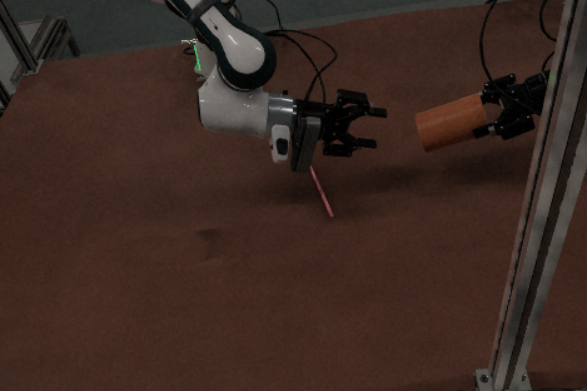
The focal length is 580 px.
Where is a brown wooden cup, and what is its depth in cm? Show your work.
Position in the image: (431, 128)
Endpoints: (419, 134), (485, 112)
Apparent size = √((485 - 419)² + (134 - 112)²) = 70 px
Actual size ≈ 12.6 cm
Distance = focal length × actual size / apparent size = 580 × 12.6 / 70 = 104.4 cm
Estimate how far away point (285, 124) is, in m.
1.084
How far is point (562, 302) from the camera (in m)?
1.028
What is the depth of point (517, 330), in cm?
79.5
